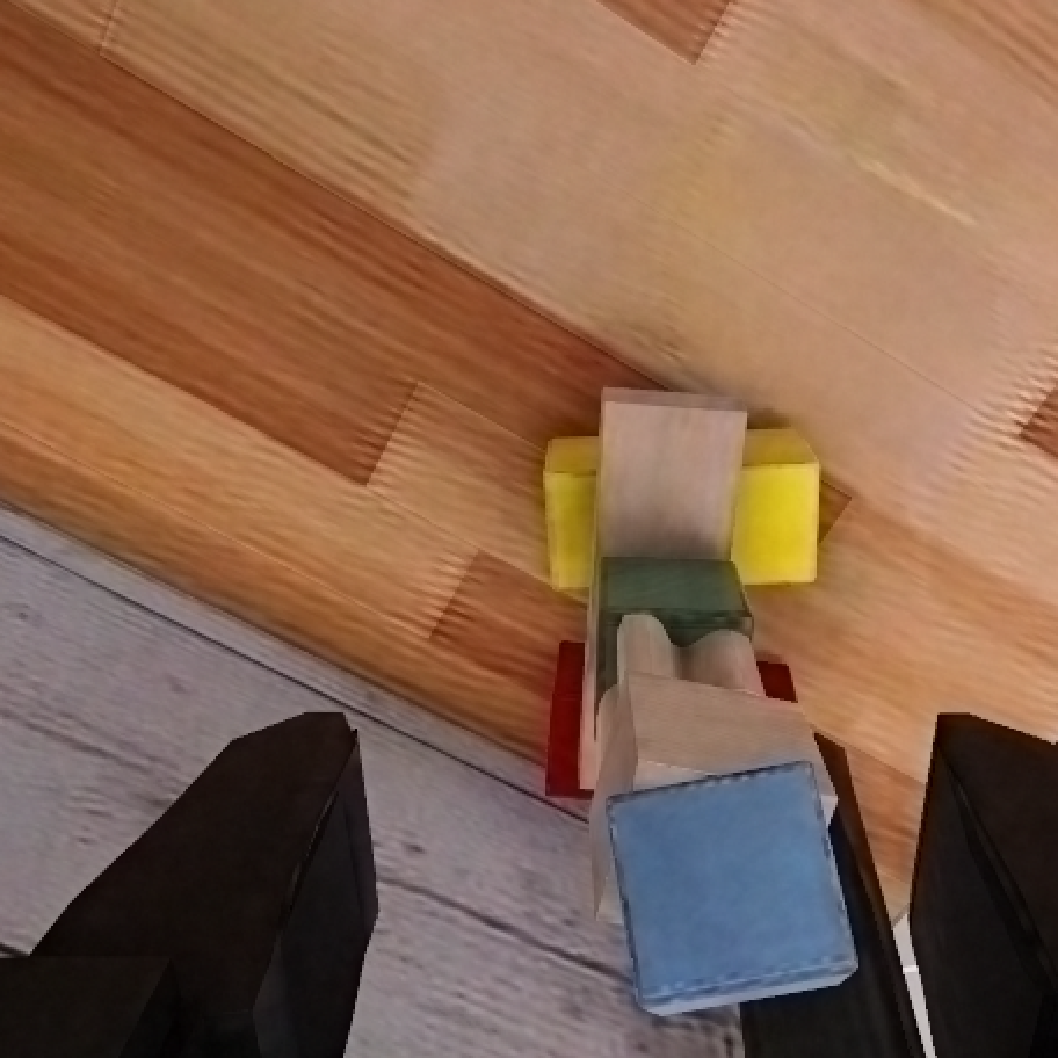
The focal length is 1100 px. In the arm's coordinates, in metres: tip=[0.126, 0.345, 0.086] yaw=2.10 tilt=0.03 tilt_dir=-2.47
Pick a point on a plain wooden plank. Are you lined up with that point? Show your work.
Plain wooden plank: pixel (643, 453)
Spot straight below the gripper: (634, 445)
Gap right in the picture ≈ 0.003 m
Gap up in the picture ≈ -0.002 m
Picture right, in the arm's axes = (cos(yaw), sin(yaw)) = (cos(2.10), sin(2.10)) = (-0.505, 0.863)
Picture up, in the arm's axes = (-sin(yaw), cos(yaw)) = (-0.863, -0.505)
Move = gap right × picture right + gap up × picture up = 0.003 × (-0.505, 0.863) + (-0.002) × (-0.863, -0.505) = (0.000, 0.004) m
New position = tip + move = (0.126, 0.345) + (0.000, 0.004) = (0.126, 0.349) m
Length of the move = √(0.000² + 0.004²) = 0.004 m
Lined up (within 0.02 m)? 0.004 < 0.02, so yes
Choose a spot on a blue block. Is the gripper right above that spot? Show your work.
Blue block: pixel (752, 894)
Spot straight below the gripper: (634, 445)
Gap right in the picture ≈ 0.015 m
Gap up in the picture ≈ -0.033 m
Picture right, in the arm's axes = (cos(yaw), sin(yaw)) = (cos(2.10), sin(2.10)) = (-0.505, 0.863)
Picture up, in the arm's axes = (-sin(yaw), cos(yaw)) = (-0.863, -0.505)
Move = gap right × picture right + gap up × picture up = 0.015 × (-0.505, 0.863) + (-0.033) × (-0.863, -0.505) = (0.021, 0.030) m
New position = tip + move = (0.126, 0.345) + (0.021, 0.030) = (0.147, 0.375) m
Length of the move = √(0.021² + 0.030²) = 0.037 m
Lined up (within 0.02 m)? 0.037 ≥ 0.02, so no
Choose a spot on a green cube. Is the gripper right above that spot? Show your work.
Green cube: pixel (676, 602)
Spot straight below the gripper: (634, 445)
Gap right in the picture ≈ 0.007 m
Gap up in the picture ≈ -0.023 m
Picture right, in the arm's axes = (cos(yaw), sin(yaw)) = (cos(2.10), sin(2.10)) = (-0.505, 0.863)
Picture up, in the arm's axes = (-sin(yaw), cos(yaw)) = (-0.863, -0.505)
Move = gap right × picture right + gap up × picture up = 0.007 × (-0.505, 0.863) + (-0.023) × (-0.863, -0.505) = (0.016, 0.018) m
New position = tip + move = (0.126, 0.345) + (0.016, 0.018) = (0.142, 0.363) m
Length of the move = √(0.016² + 0.018²) = 0.024 m
Lined up (within 0.02 m)? 0.024 ≥ 0.02, so no
